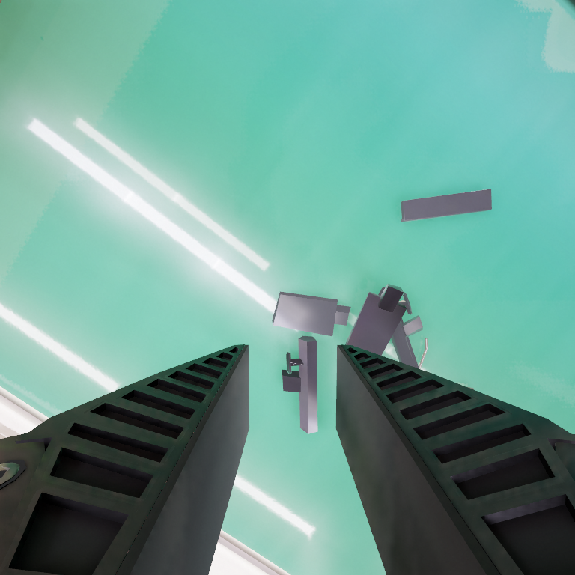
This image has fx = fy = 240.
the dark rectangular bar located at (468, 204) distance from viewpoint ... 10.5 cm
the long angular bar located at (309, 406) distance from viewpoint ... 11.1 cm
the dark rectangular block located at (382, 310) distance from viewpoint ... 10.3 cm
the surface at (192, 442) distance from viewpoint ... 3.3 cm
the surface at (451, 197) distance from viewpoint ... 10.5 cm
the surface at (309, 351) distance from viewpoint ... 10.8 cm
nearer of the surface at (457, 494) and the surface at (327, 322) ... the surface at (457, 494)
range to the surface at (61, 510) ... 2.5 cm
